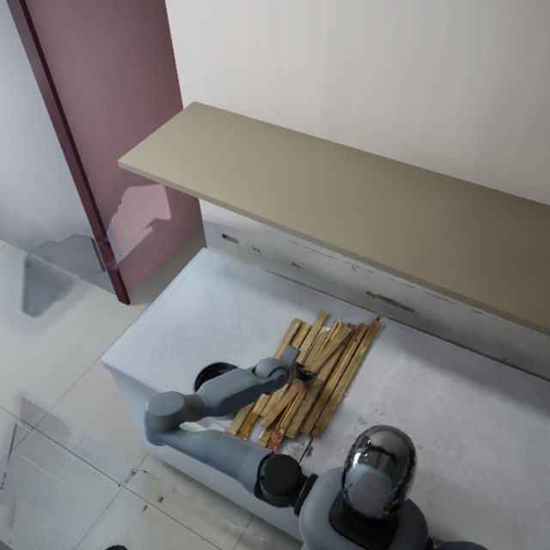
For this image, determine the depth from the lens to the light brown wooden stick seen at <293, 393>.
1.8 meters.
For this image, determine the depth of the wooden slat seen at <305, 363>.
1.9 meters.
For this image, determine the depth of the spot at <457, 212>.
1.5 meters.
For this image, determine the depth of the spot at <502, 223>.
1.5 meters.
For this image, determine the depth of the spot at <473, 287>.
1.3 meters.
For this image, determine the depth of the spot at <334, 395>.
1.8 meters.
